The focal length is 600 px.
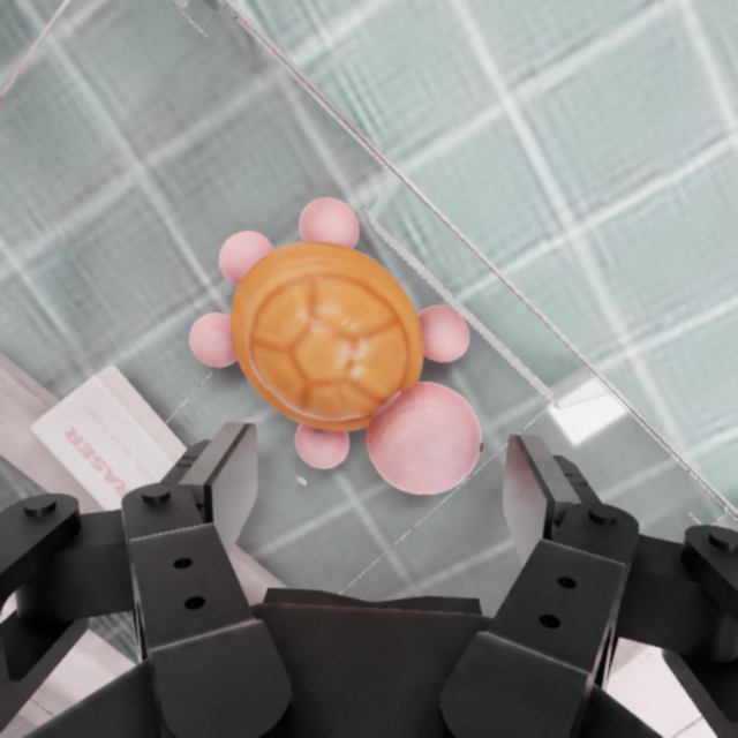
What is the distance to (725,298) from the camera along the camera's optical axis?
0.554 feet

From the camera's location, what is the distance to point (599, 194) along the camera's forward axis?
16.3 centimetres

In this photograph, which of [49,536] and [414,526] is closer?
[49,536]

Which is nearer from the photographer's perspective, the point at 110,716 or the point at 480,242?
the point at 110,716

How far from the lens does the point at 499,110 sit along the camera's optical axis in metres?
0.158

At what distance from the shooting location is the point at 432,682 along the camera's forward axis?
71mm

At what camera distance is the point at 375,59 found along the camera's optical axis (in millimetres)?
156

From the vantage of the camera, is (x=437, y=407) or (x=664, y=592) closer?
(x=664, y=592)

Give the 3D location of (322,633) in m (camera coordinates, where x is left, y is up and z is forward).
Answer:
(0.006, -0.034, 0.078)

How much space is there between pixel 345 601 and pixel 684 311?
0.135 meters

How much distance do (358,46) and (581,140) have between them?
6.4 cm

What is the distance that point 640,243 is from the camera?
0.166 m

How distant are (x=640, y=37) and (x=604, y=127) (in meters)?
0.022

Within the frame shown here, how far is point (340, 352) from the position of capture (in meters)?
0.140

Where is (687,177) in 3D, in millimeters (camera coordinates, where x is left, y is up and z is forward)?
(-85, 51, 161)

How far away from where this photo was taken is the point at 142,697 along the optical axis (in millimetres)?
67

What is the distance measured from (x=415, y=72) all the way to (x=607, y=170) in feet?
0.188
